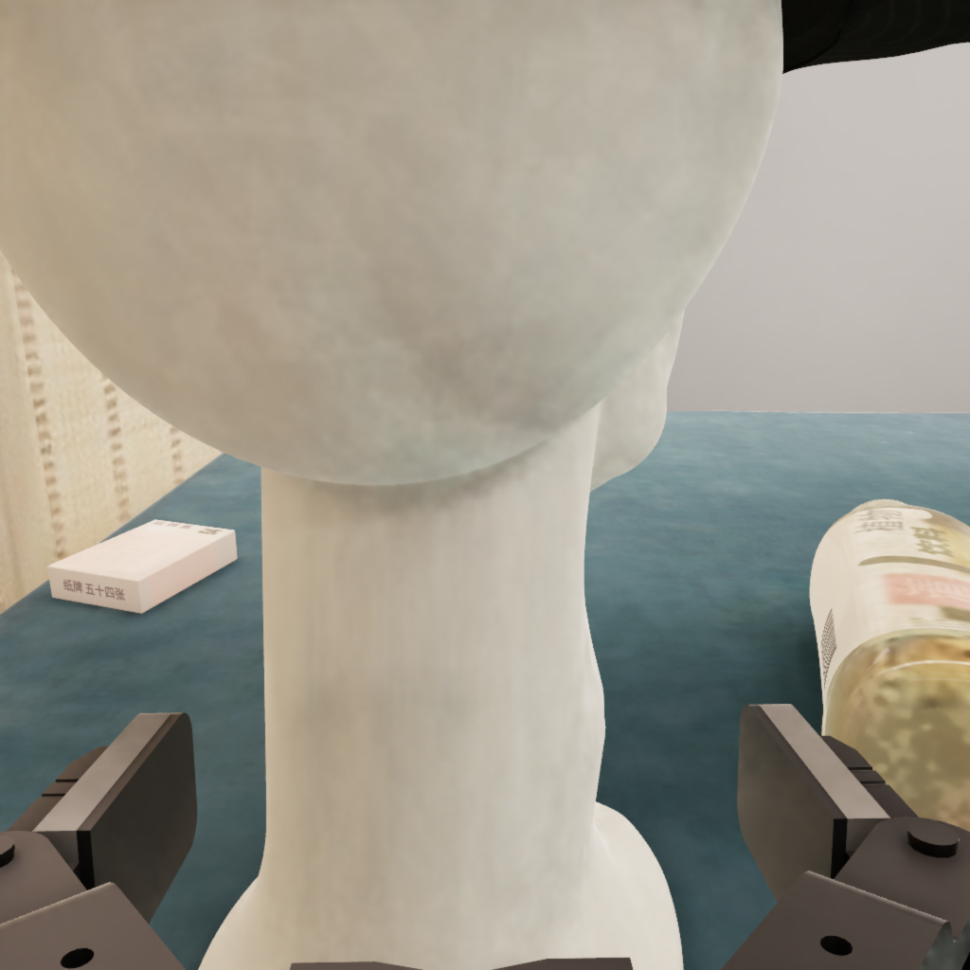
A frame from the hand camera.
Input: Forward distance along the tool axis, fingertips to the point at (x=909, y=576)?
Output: 14.2 centimeters
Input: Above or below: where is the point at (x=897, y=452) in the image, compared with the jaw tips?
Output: Above
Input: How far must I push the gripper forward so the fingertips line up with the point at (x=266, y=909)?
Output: 3.1 centimeters
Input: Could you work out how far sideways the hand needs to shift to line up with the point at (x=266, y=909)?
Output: Left by 4.2 centimeters
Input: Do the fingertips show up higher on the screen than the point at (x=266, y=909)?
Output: Yes
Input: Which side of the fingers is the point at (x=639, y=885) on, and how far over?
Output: Right by 4.1 centimeters
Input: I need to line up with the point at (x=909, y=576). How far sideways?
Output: Right by 14.0 centimeters
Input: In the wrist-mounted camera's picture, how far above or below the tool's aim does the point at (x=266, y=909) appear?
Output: Down by 4.9 centimeters
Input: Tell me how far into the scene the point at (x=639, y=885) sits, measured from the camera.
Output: 22.5 centimeters
